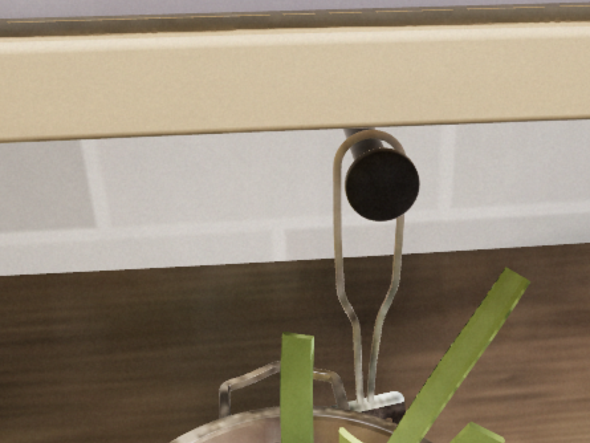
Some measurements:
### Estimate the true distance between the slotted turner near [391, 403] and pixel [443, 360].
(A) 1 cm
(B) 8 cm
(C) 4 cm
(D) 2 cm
B

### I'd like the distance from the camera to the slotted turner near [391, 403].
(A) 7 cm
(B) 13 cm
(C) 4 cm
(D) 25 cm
D

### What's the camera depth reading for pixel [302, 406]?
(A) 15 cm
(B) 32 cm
A

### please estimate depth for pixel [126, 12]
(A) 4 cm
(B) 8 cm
B

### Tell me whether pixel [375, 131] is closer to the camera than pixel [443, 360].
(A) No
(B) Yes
A

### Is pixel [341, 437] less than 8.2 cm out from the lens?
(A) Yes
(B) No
B

